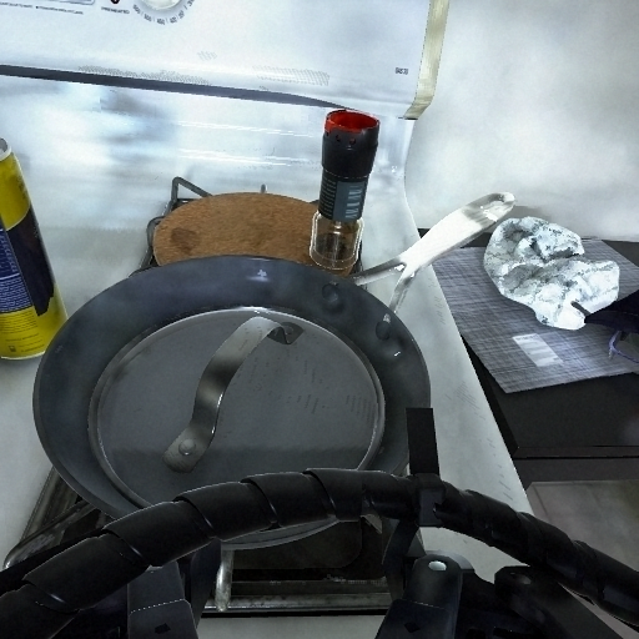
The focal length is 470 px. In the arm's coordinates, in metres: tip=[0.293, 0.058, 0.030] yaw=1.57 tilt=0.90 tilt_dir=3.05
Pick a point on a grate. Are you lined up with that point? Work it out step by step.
Grate: pixel (226, 567)
Going straight down, the gripper lands at: (284, 630)
Offset right in the image ≈ -0.030 m
Offset up in the image ≈ 0.015 m
Image right, in the arm's axes = (cos(yaw), sin(yaw)) = (cos(1.57), sin(1.57)) = (0.001, 1.000)
Image up, in the arm's axes = (-sin(yaw), cos(yaw)) = (-1.000, 0.001)
Move = offset right × image right + offset up × image up = -0.030 × (0.001, 1.000) + 0.015 × (-1.000, 0.001) = (-0.015, -0.030) m
Target = tip + move = (0.293, 0.058) + (-0.015, -0.030) = (0.278, 0.028) m
Distance to move = √((-0.015)² + (-0.030)²) = 0.034 m
Lined up (within 0.02 m)? 0.034 ≥ 0.02, so no
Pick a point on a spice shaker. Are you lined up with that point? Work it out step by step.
Spice shaker: pixel (351, 146)
Going straight down, the gripper lands at: (284, 630)
Offset right in the image ≈ 0.025 m
Offset up in the image ≈ 0.250 m
Image right, in the arm's axes = (cos(yaw), sin(yaw)) = (cos(1.57), sin(1.57)) = (0.001, 1.000)
Image up, in the arm's axes = (-sin(yaw), cos(yaw)) = (-1.000, 0.001)
Move = offset right × image right + offset up × image up = 0.025 × (0.001, 1.000) + 0.250 × (-1.000, 0.001) = (-0.250, 0.025) m
Target = tip + move = (0.293, 0.058) + (-0.250, 0.025) = (0.043, 0.083) m
Distance to move = √((-0.250)² + 0.025²) = 0.251 m
Lined up (within 0.02 m)? 0.251 ≥ 0.02, so no
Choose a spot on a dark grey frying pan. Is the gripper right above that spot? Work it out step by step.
Dark grey frying pan: pixel (69, 431)
Going straight down, the gripper lands at: (284, 630)
Offset right in the image ≈ -0.113 m
Offset up in the image ≈ 0.064 m
Image right, in the arm's axes = (cos(yaw), sin(yaw)) = (cos(1.57), sin(1.57)) = (0.001, 1.000)
Image up, in the arm's axes = (-sin(yaw), cos(yaw)) = (-1.000, 0.001)
Move = offset right × image right + offset up × image up = -0.113 × (0.001, 1.000) + 0.064 × (-1.000, 0.001) = (-0.064, -0.113) m
Target = tip + move = (0.293, 0.058) + (-0.064, -0.113) = (0.229, -0.055) m
Distance to move = √((-0.064)² + (-0.113)²) = 0.130 m
Lined up (within 0.02 m)? 0.130 ≥ 0.02, so no
